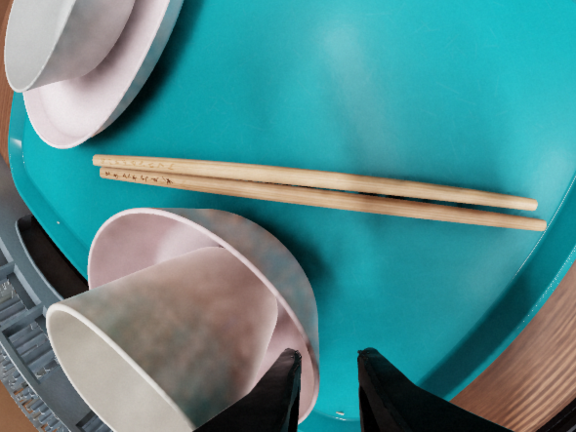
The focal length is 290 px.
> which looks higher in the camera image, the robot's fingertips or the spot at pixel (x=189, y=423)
The robot's fingertips are higher in the camera image.
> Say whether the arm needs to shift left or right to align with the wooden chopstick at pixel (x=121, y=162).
Confirmed: left.
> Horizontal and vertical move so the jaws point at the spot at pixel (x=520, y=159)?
Adjust 0.080 m to the right and 0.066 m up.
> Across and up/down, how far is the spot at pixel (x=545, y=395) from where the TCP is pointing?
That's 0.150 m to the right and 0.082 m down.
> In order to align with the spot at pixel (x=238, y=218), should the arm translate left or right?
The spot at pixel (x=238, y=218)? left.
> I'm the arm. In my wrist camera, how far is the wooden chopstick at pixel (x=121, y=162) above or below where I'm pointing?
Move 0.060 m up.
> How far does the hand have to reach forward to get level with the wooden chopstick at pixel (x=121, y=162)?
Around 0.067 m forward.
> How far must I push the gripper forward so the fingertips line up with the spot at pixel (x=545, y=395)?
0.018 m.
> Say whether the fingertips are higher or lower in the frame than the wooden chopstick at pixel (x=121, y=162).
The fingertips are lower in the frame.
